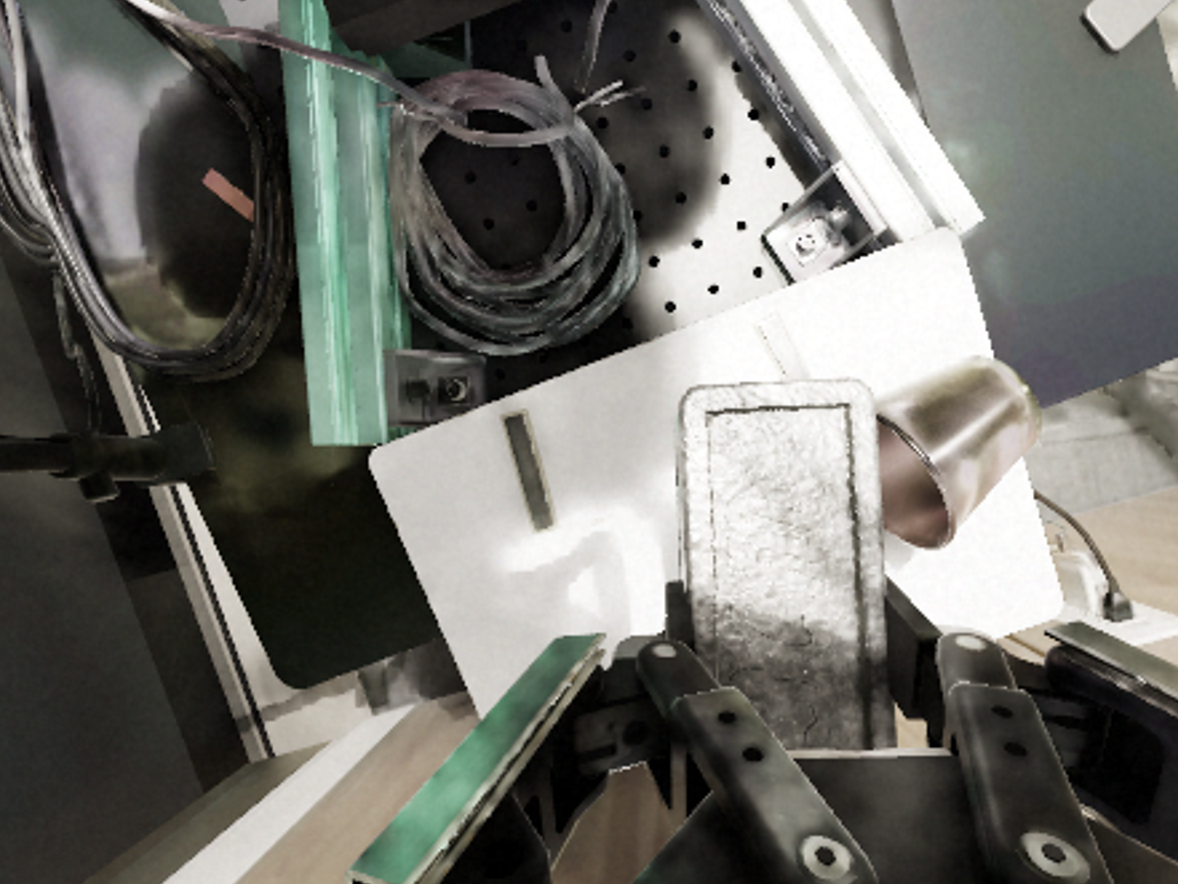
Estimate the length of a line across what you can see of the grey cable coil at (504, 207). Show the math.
True size ~ 12.2 cm
Edges: (390, 220), (629, 194)
Size in pixels = sqrt((629 - 390)**2 + (220 - 194)**2) = 240 px
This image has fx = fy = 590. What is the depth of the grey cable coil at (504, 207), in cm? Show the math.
Depth = focal length * true size / size in pixels = 590 * 12.2 / 240 = 30.0 cm
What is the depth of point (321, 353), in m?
0.291
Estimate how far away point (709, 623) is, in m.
0.147
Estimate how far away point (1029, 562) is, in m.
0.294
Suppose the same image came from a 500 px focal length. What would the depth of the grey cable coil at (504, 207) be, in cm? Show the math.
Depth = focal length * true size / size in pixels = 500 * 12.2 / 240 = 25.4 cm
